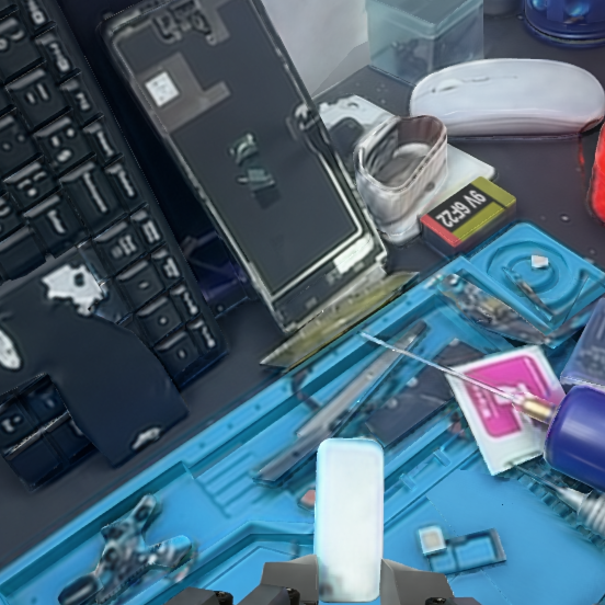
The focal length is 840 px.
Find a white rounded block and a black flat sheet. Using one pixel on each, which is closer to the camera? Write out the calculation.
White rounded block: pixel (362, 479), depth ≈ 23.3 cm
Black flat sheet: pixel (114, 386), depth ≈ 36.6 cm
Comparison: 23.3 < 36.6
Closer to the camera: white rounded block
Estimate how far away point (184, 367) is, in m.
0.392
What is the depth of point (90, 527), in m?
0.348
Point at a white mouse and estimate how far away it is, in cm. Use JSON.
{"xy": [562, 89], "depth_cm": 47.2}
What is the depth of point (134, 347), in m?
0.368
